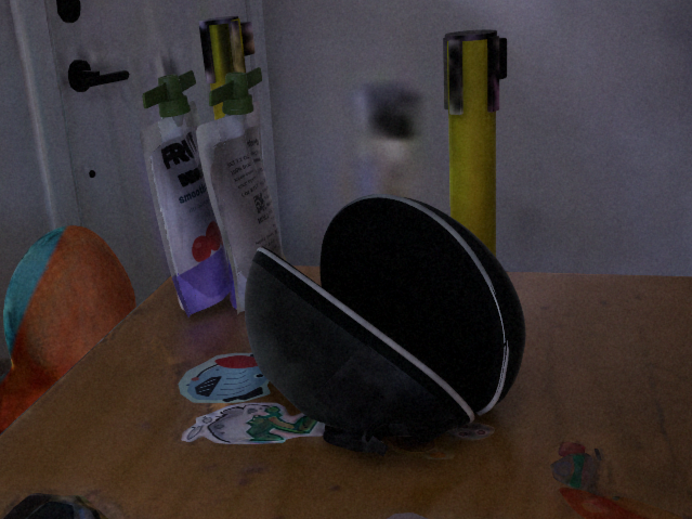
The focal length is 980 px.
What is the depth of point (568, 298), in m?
0.542
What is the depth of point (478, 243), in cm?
42.6
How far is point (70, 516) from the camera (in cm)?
38.6
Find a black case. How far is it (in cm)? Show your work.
Position in the image: (458, 341)
Edge pixels: (270, 382), (502, 266)
Span in pixels = sqrt((502 - 270)^2 + (382 - 266)^2) = 259 px
Real span ≈ 11.6 cm
Distance = focal length * real span / span in pixels = 980 * 11.6 / 259 = 43.9 cm
